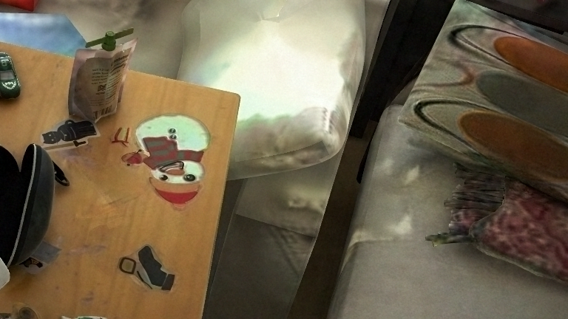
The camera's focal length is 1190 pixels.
Which is further off, the surface at column 511, row 124 or the surface at column 15, row 76? The surface at column 511, row 124.
Which is further off, the surface at column 434, row 67 or the surface at column 121, row 61? The surface at column 434, row 67.
how far between the surface at column 434, row 67 and the surface at column 105, row 97
Measure in m. Round it. Around 1.0m.
I'm wondering how far the surface at column 200, row 187 is from the surface at column 140, row 150. Measure in m. Round it. Around 0.1m.
How far is the surface at column 105, row 97 from where the picture was taken, in m? Round it. Around 1.5m.
